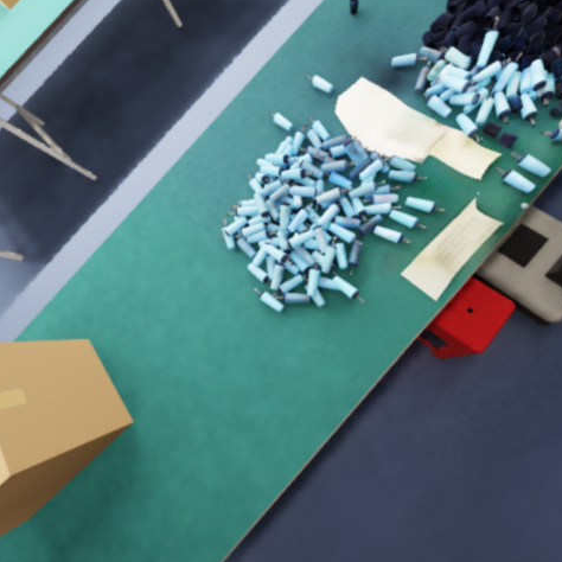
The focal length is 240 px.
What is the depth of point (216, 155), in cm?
106.3
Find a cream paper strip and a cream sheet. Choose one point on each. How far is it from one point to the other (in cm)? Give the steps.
Cream paper strip: pixel (473, 160), depth: about 84.8 cm
Cream sheet: pixel (416, 141), depth: about 89.8 cm
Offset in the image plane: about 20.0 cm
Depth offset = 89.8 - 84.8 = 5.0 cm
Distance = sqrt(offset in the image plane^2 + depth offset^2) = sqrt(20.0^2 + 5.0^2) = 20.6 cm
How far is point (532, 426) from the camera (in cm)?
129.6
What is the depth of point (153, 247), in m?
1.03
